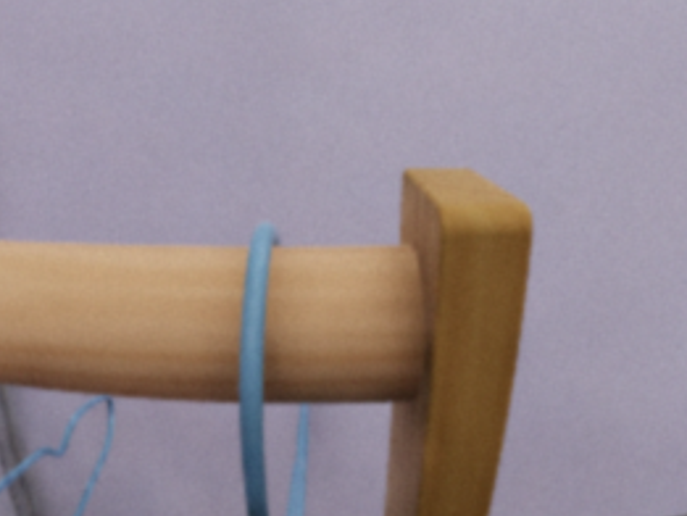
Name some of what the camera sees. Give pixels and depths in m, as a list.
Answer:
- blue hanger (256, 514): 0.098 m
- wooden clothes rack (72, 322): 0.093 m

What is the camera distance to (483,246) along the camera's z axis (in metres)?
0.083

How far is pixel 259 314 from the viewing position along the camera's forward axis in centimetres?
9.0

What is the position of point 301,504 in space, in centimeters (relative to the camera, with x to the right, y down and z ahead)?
(-2.1, 12.9, 29.4)

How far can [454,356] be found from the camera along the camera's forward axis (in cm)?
8.9

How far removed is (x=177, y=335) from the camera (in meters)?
0.093

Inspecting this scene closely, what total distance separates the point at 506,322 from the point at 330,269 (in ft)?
0.099

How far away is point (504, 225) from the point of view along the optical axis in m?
0.082

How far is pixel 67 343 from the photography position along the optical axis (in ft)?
0.305

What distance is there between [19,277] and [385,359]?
0.064 meters

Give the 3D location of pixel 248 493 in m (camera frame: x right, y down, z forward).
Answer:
(-0.016, 0.040, 0.095)

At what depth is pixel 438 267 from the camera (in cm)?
8.5

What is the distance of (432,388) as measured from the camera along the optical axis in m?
0.091

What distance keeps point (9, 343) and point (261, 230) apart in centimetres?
5.0

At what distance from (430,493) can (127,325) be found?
5.9cm
